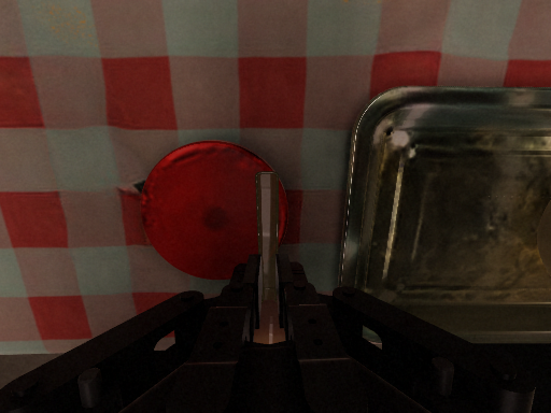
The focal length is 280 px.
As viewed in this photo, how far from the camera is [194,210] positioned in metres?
0.181

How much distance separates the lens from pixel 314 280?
0.704 ft

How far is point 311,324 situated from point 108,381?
0.189 feet

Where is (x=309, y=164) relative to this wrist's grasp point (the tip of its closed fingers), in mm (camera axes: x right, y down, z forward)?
(26, -66, 37)

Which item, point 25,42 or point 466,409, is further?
point 25,42

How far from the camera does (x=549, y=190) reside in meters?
0.195

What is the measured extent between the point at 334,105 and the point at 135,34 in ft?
0.406

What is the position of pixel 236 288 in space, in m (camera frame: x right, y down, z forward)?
(-0.015, 0.032, 0.109)

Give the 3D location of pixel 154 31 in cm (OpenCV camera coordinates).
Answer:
(-7.0, -10.1, 16.1)

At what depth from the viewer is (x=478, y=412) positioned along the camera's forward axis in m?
0.066

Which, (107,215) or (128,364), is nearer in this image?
(128,364)

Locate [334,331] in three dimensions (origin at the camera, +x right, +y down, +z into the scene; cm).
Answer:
(1.6, 3.4, 7.7)

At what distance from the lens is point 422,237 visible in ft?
0.669

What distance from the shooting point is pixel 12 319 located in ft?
0.718

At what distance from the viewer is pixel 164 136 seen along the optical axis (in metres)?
0.179

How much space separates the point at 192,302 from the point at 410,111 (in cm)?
15.5

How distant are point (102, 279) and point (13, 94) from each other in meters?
0.132

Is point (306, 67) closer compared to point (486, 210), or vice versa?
point (306, 67)

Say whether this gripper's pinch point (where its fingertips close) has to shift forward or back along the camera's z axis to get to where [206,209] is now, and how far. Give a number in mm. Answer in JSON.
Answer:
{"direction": "forward", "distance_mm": 30}

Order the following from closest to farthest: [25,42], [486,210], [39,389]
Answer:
[39,389], [25,42], [486,210]

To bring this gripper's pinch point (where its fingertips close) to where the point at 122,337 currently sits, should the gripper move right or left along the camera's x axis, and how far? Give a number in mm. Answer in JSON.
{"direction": "left", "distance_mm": 42}

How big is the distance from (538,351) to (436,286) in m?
0.347

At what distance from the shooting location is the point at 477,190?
19.4cm

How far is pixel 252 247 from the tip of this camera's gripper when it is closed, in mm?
43

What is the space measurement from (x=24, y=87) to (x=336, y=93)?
0.619 feet

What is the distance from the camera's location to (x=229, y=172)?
0.570 ft

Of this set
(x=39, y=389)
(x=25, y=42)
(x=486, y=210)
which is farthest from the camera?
(x=486, y=210)
